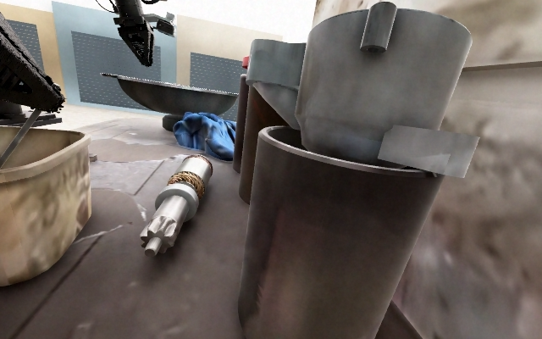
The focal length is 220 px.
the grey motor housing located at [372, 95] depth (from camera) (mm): 86
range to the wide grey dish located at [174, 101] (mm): 542
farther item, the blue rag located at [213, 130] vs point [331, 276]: blue rag located at [213, 130]
